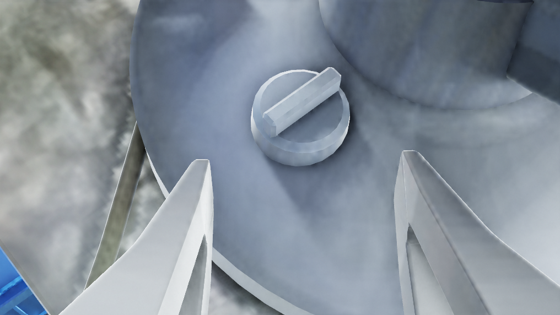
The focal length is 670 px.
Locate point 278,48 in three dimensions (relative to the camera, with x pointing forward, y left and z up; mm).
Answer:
(191, 0, 31)

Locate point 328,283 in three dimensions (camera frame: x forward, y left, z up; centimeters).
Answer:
(17.1, -1.2, -3.2)

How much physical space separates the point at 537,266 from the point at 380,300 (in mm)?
41

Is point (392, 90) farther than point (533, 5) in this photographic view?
Yes

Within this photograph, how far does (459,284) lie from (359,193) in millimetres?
81

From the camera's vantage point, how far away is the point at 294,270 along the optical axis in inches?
6.78

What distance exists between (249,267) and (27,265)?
69mm

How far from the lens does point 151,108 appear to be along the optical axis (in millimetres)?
193

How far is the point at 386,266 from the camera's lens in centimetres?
17.0

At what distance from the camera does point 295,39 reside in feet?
0.629

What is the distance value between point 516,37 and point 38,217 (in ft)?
0.471

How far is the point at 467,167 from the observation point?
176 millimetres

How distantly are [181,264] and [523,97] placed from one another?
0.379 ft

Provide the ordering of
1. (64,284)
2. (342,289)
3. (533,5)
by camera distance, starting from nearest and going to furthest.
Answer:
(533,5)
(342,289)
(64,284)

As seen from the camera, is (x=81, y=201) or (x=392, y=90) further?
(x=81, y=201)

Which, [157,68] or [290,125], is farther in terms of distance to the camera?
[157,68]

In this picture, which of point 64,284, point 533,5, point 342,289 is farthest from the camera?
point 64,284

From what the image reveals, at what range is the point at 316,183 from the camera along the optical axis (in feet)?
0.576

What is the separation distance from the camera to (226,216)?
178 millimetres

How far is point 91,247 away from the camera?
0.198m

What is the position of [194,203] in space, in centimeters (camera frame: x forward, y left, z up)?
(11.4, 1.5, -0.8)

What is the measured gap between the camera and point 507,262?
92 millimetres

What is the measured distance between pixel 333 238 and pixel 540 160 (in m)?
0.059
